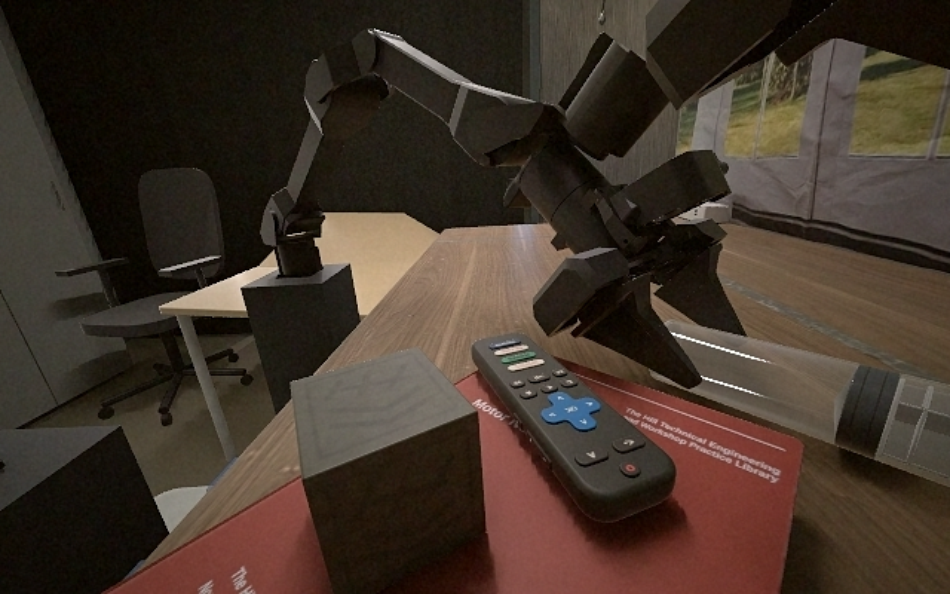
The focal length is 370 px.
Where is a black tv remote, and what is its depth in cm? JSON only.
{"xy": [579, 449], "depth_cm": 14.3}
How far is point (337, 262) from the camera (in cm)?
166.8
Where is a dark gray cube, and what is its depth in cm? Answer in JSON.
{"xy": [422, 505], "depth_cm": 11.5}
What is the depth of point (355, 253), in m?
1.729
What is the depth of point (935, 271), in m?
0.481
